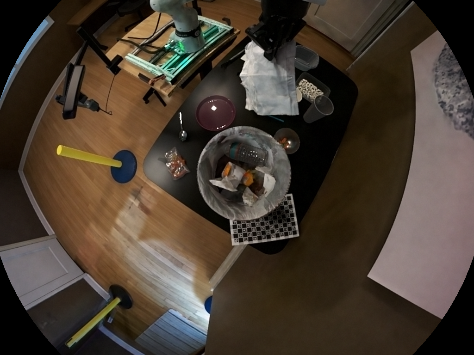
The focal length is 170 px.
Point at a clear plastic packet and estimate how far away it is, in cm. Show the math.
Position in the image: (179, 169)
Edge pixels: (167, 170), (182, 158)
Size in the image = √((182 - 167)² + (170 - 158)²) = 19 px
True size ≈ 8.8 cm
Depth = focal length × true size / size in the image = 170 × 8.8 / 19 = 78.7 cm
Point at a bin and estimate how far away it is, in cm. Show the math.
Position in the image: (282, 159)
Edge pixels: (201, 153), (286, 195)
Size in the image = √((286 - 201)² + (195 - 153)²) = 95 px
True size ≈ 27.6 cm
Depth = focal length × true size / size in the image = 170 × 27.6 / 95 = 49.4 cm
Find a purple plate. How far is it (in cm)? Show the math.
Position in the image: (221, 108)
Edge pixels: (195, 113), (235, 113)
Size in the image = 235 - 195 = 40 px
True size ≈ 18.8 cm
Depth = focal length × true size / size in the image = 170 × 18.8 / 40 = 79.9 cm
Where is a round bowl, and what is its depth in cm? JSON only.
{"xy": [294, 146], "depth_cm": 76.3}
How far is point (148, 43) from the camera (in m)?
0.644
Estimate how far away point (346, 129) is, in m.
0.823
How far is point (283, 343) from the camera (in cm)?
32.0
